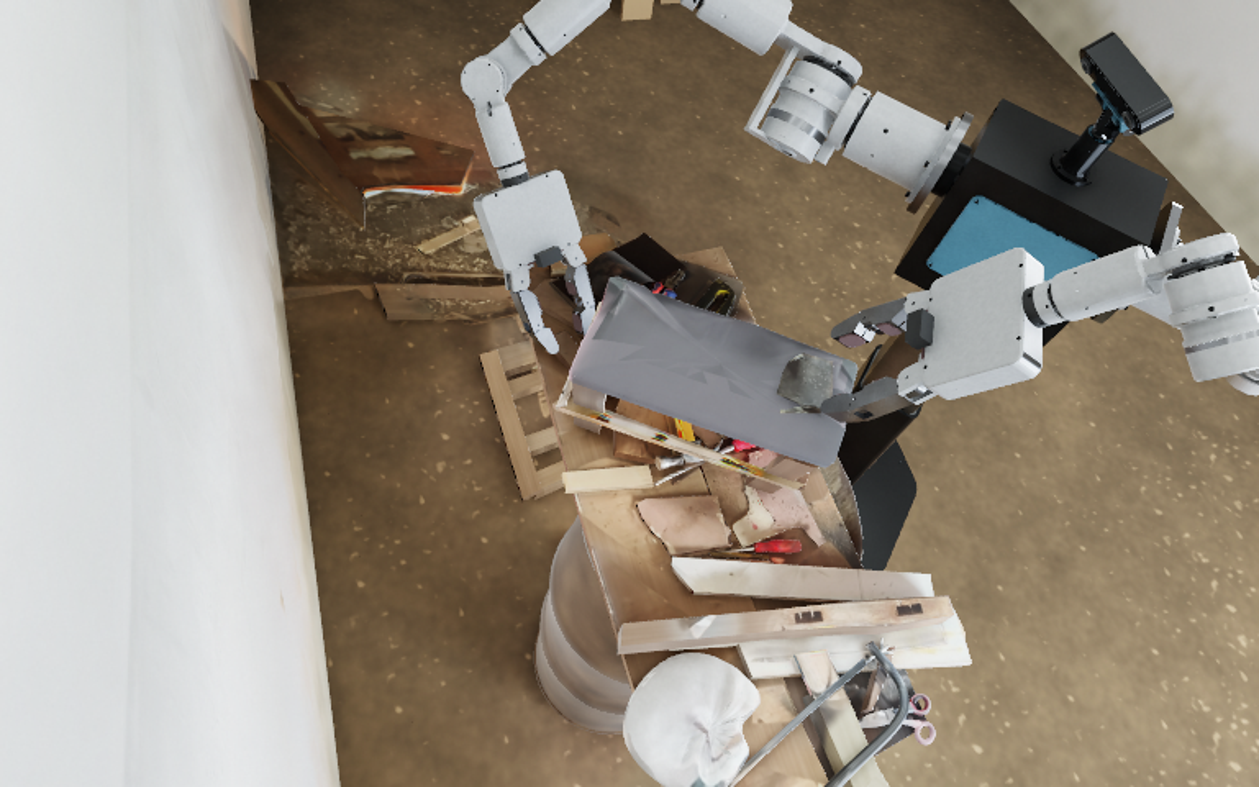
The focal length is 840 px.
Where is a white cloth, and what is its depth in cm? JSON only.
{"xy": [692, 730], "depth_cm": 116.9}
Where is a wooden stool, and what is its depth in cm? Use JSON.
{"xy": [654, 353], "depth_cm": 119.0}
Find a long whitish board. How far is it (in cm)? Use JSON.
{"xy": [905, 584], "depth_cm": 139.1}
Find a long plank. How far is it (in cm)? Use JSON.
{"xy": [448, 305], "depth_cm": 261.9}
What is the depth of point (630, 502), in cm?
139.4
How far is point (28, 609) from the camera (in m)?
0.58
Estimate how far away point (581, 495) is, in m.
1.39
